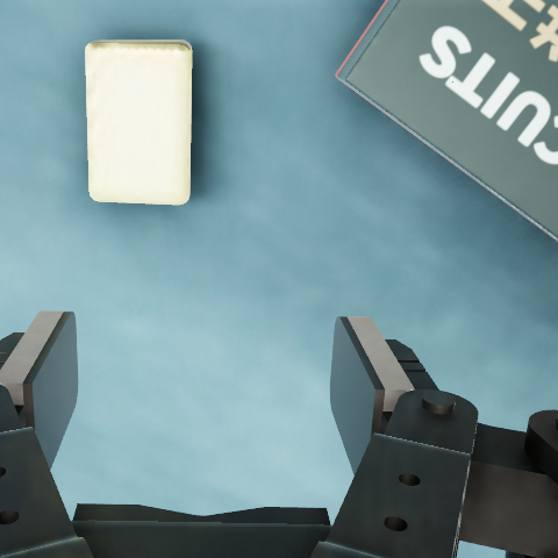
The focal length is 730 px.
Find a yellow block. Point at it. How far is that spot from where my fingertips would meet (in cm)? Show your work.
Where the fingertips would meet: pixel (204, 360), depth ≈ 15.6 cm
Yellow block: pixel (144, 112), depth ≈ 17.9 cm
Forward = object depth − fingertip depth = 17.9 − 15.6 = 2.3 cm
Right of the fingertips ≈ -1.5 cm
Down from the fingertips ≈ -5.8 cm
Straight-line distance = √(forward² + right² + down²) = √(2.3² + (-1.5)² + (-5.8)²) = 6.4 cm
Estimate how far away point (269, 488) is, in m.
0.234
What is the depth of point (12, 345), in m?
0.144
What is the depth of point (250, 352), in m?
0.219
